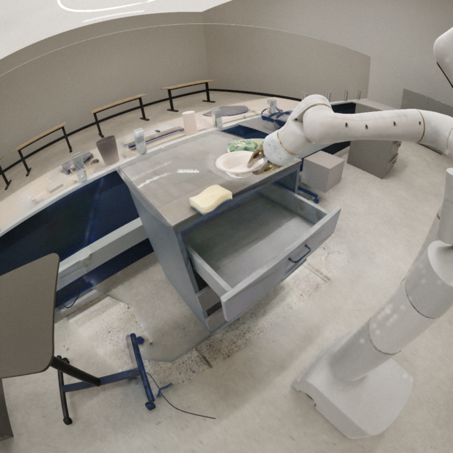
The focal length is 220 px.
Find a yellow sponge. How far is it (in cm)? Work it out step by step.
Location: (212, 196)
Edges: (194, 208), (227, 189)
Apparent span = sqrt((227 - 194)^2 + (208 - 189)^2) = 38 px
Physical span: about 11.4 cm
Distance = focal length * physical span / apparent span = 220 * 11.4 / 38 = 66.0 cm
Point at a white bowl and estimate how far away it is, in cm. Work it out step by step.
Location: (232, 167)
Edges: (215, 164), (261, 164)
Apparent span = 261 - 215 = 46 px
Physical span: about 14.1 cm
Distance = focal length * physical span / apparent span = 220 * 14.1 / 46 = 67.4 cm
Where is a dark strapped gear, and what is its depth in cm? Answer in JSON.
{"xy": [278, 123], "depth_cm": 121.9}
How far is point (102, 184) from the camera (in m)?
1.12
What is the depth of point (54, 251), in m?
1.08
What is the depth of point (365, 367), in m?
0.54
